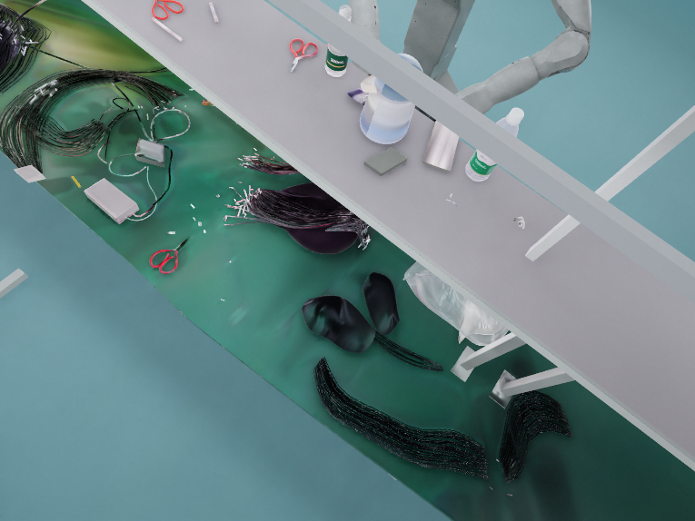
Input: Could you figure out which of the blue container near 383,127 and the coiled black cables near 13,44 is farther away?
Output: The coiled black cables
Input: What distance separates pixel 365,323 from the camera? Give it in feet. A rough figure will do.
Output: Roughly 5 feet
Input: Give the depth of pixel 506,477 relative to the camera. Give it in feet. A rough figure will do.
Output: Roughly 4 feet
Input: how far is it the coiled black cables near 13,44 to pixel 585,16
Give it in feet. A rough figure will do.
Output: Roughly 7 feet
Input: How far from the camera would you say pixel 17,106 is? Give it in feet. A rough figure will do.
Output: Roughly 5 feet
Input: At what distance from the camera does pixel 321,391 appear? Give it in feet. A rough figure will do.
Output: Roughly 4 feet
